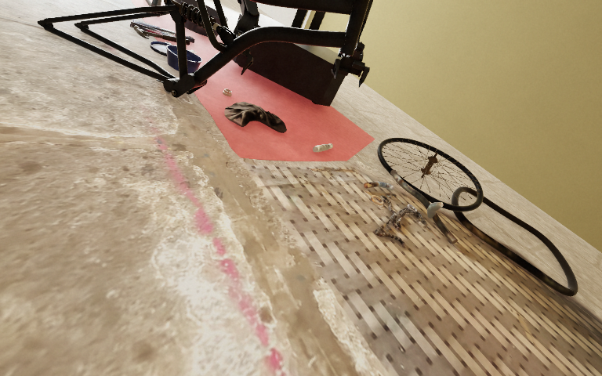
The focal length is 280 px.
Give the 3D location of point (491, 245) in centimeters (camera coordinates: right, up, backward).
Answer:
(76.8, -23.2, -113.0)

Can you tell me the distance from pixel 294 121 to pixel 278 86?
17.21 inches

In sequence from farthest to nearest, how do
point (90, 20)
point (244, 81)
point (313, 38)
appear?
point (244, 81)
point (90, 20)
point (313, 38)

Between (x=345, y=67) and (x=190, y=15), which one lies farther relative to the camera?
(x=345, y=67)

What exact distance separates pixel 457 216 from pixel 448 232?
242 mm

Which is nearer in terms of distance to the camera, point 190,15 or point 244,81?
point 190,15

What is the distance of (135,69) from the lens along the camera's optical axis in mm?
938

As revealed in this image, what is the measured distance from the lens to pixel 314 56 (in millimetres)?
1387

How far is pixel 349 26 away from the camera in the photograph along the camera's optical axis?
2.500ft

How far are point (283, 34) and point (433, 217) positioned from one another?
2.672 ft

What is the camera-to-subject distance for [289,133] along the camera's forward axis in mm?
1146

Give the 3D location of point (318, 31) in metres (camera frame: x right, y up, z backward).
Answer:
(0.050, 0.439, -0.789)

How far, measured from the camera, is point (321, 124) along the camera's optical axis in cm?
141.6

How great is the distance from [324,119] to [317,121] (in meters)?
0.09

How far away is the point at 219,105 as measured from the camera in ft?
3.50

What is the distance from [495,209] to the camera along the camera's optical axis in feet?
5.05

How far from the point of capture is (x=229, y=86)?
1267 millimetres

